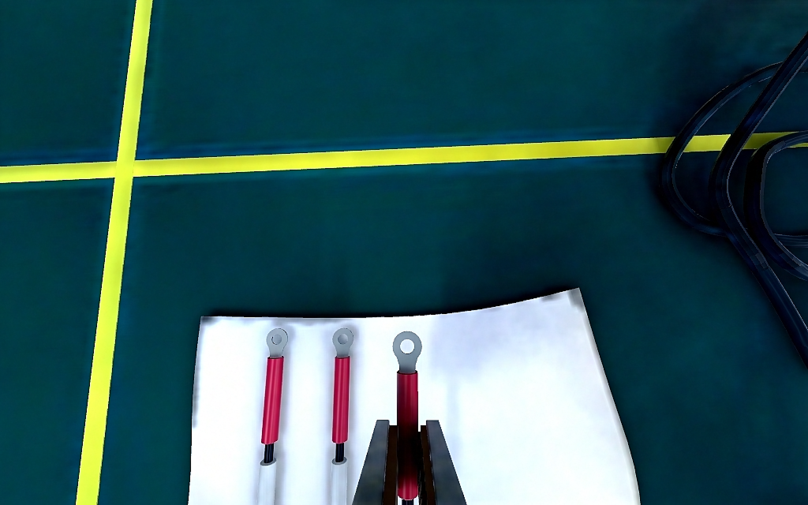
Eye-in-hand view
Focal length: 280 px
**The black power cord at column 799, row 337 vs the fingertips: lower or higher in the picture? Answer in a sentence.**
In the picture, the black power cord at column 799, row 337 appears higher than the fingertips.

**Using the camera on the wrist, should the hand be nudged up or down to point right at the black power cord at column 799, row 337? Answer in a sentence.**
For pointing at the black power cord, the required shift in the wrist image is up.

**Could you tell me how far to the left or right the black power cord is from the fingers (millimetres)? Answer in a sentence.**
The horizontal offset in the image from the tool tip to the black power cord is 209 millimetres right.

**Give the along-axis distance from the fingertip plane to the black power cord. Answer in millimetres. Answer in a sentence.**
The forward offset of the black power cord from the gripper's fingertips along the gripper's axis is 55 millimetres.

